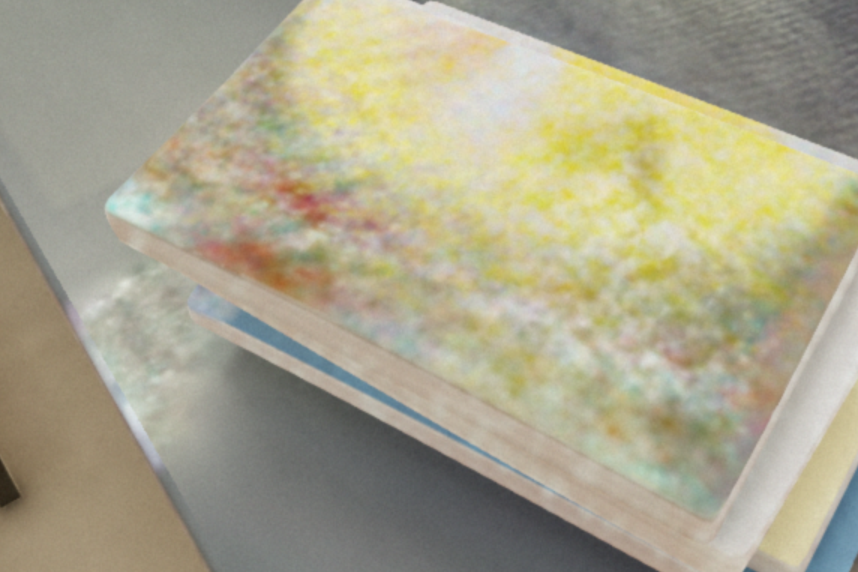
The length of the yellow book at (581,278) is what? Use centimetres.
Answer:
20.3 centimeters.
